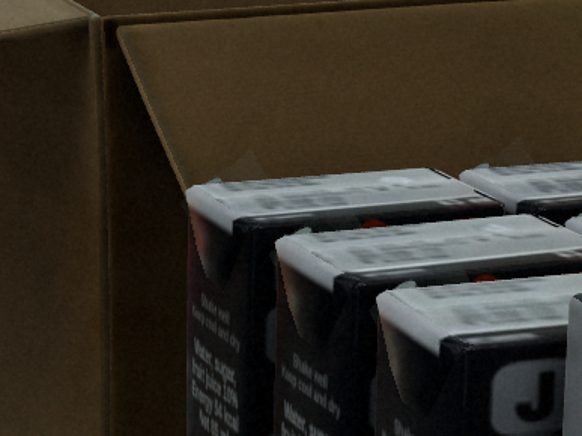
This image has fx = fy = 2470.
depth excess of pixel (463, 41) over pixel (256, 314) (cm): 18.4
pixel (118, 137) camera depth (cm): 57.6
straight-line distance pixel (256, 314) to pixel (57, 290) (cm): 21.3
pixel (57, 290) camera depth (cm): 61.7
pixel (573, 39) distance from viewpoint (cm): 60.4
